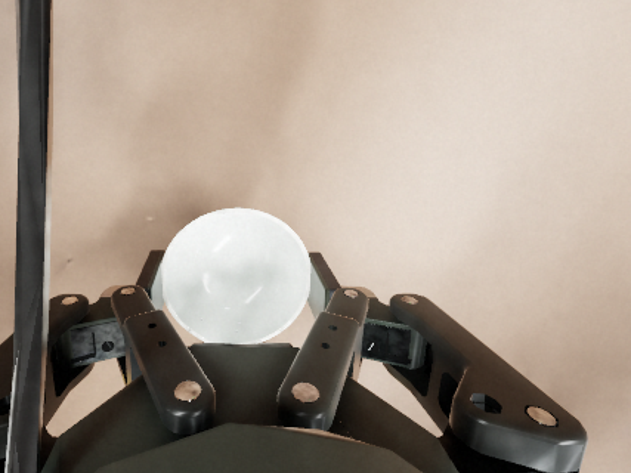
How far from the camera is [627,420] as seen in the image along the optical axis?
32.2 centimetres

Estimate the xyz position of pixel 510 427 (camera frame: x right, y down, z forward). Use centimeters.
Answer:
(3.7, 3.8, 9.4)

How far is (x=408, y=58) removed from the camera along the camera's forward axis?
0.642ft

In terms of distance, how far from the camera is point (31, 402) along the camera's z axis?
0.057 metres

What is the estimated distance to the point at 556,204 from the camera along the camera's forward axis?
24.7 cm

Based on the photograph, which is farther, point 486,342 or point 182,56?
point 486,342

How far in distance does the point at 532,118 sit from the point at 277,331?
0.567 ft

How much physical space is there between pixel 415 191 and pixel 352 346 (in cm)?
13.5

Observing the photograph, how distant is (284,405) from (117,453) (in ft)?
0.115

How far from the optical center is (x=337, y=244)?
224 millimetres

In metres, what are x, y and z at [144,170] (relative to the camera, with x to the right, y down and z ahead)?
(-0.092, -0.035, 0.181)

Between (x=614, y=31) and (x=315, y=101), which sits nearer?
(x=315, y=101)

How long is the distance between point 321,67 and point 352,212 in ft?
0.261

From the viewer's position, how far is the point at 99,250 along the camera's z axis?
190mm

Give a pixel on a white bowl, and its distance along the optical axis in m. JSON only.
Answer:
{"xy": [243, 293], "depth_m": 0.187}

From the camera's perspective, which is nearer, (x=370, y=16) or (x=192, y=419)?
(x=192, y=419)

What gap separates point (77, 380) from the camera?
113 mm

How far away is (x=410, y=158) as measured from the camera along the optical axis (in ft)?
0.708
